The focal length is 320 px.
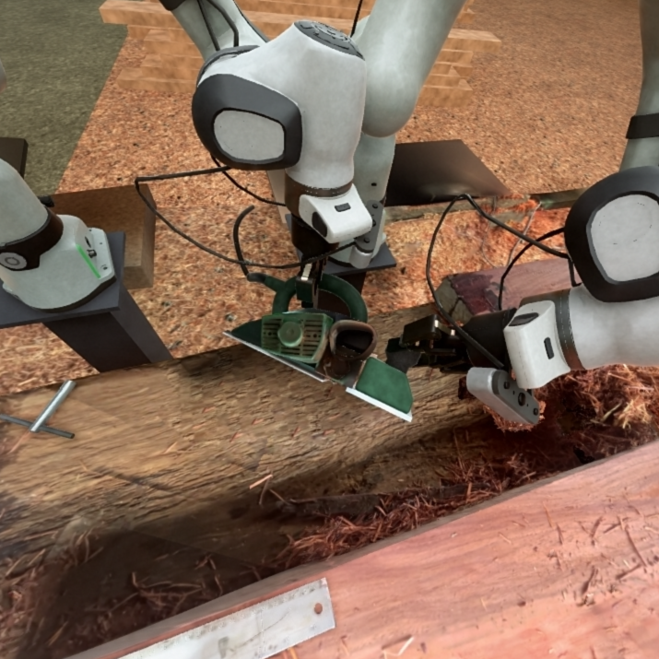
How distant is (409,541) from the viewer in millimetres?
389

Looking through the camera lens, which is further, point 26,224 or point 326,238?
point 26,224

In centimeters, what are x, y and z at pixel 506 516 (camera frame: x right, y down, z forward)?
(23.5, 24.7, 41.3)

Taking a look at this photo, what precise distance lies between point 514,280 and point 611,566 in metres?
0.490

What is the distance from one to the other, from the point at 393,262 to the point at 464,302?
0.215 meters

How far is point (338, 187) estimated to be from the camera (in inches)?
15.23

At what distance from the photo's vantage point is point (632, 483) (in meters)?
0.449

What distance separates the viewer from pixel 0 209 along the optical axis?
475 mm

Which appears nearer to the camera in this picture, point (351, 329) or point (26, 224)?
point (351, 329)

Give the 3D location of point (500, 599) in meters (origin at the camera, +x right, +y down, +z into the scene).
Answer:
(0.201, 0.315, 0.363)

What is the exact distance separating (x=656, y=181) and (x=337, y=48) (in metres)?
0.288

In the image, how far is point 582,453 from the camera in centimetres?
52.7

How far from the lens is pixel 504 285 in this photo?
0.657 meters

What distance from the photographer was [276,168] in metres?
0.361

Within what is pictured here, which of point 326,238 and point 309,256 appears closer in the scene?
point 326,238

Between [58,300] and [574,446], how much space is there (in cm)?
96.6

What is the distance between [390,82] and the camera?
0.412 metres

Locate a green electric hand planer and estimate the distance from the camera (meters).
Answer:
(339, 362), 0.462 meters
